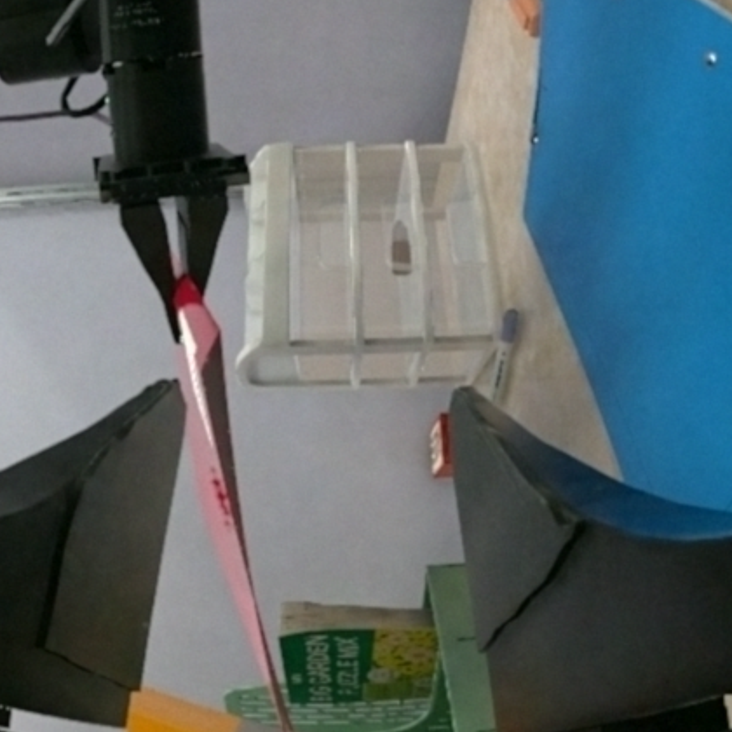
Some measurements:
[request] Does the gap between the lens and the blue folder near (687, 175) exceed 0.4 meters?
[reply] no
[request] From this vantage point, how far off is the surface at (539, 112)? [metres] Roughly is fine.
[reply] 0.39
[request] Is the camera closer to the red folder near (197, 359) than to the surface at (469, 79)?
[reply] yes
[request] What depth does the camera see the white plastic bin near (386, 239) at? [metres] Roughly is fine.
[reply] 0.59
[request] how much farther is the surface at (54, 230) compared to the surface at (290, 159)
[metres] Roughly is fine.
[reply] 0.34
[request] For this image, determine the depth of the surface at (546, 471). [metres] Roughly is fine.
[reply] 0.10
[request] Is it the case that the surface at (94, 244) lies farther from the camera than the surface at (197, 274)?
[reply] yes
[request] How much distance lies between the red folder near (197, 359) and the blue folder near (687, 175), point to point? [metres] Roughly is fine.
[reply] 0.20
